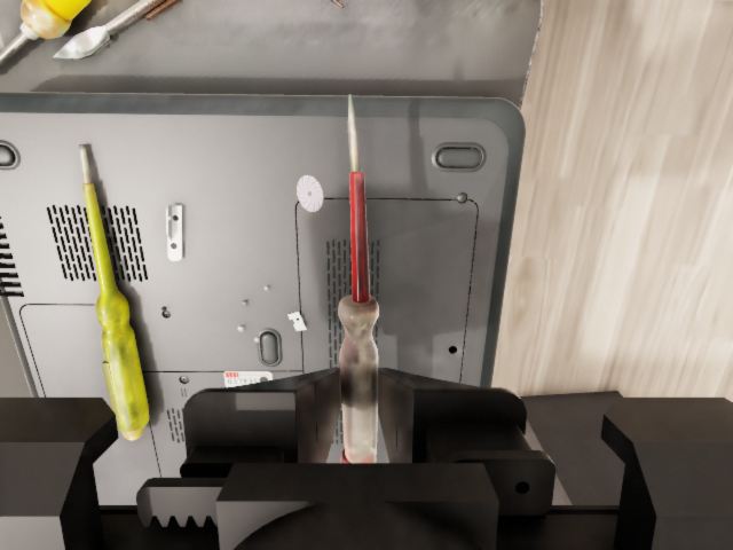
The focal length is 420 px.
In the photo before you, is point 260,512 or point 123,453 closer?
point 260,512

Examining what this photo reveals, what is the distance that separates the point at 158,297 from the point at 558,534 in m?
0.184

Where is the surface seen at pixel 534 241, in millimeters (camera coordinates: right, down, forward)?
(205, -41, 514)

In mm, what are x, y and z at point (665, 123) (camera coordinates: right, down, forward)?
(332, -168, 467)

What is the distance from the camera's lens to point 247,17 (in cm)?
19.3

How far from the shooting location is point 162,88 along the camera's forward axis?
0.204 meters

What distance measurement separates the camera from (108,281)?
19.1cm

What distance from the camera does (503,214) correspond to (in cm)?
18.8

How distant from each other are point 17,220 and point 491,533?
0.730ft

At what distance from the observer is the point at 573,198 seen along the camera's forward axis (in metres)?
0.496

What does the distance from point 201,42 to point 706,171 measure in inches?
21.52

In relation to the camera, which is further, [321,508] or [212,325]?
[212,325]

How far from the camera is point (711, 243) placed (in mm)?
509

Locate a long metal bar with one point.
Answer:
(99,39)

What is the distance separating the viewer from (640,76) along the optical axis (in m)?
0.452

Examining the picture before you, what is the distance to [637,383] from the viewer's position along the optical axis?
575mm

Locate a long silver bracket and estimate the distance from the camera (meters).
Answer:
[176,236], 0.189 meters

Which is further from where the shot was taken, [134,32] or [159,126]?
[134,32]

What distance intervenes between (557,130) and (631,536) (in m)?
0.472
